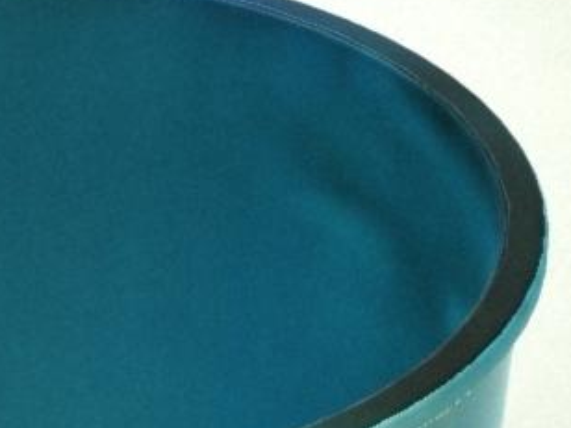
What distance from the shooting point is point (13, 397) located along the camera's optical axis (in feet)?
1.716

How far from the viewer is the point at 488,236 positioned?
1.536 feet

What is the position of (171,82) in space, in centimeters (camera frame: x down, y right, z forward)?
(-1.4, -1.2, 50.4)

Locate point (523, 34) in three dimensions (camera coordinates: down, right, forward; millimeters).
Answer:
(-24, 32, 659)

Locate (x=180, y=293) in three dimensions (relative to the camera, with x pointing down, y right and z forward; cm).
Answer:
(0.8, -1.1, 51.4)

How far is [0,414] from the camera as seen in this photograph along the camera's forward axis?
1.718 ft

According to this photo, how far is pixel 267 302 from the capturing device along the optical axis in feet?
1.669

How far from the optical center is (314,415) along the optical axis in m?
0.509

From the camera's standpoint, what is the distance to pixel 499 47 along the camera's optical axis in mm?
655

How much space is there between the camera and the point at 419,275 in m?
0.489

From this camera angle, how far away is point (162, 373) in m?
0.518

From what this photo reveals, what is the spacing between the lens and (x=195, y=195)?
0.509 metres

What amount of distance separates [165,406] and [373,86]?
50 millimetres
